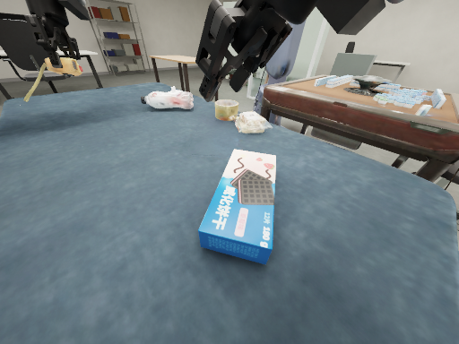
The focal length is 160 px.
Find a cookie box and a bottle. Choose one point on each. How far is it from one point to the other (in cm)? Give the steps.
Cookie box: pixel (229, 215), depth ≈ 22.4 cm
Bottle: pixel (180, 98), depth ≈ 64.9 cm
Difference in the image plane ≈ 40.9 cm
Depth difference = 64.9 - 22.4 = 42.5 cm
Straight-line distance = sqrt(difference in the image plane^2 + depth difference^2) = sqrt(40.9^2 + 42.5^2) = 59.0 cm
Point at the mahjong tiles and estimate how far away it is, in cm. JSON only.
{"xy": [439, 96], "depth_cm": 86.1}
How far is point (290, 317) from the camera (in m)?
0.18
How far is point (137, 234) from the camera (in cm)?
24.5
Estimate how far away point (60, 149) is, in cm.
41.9
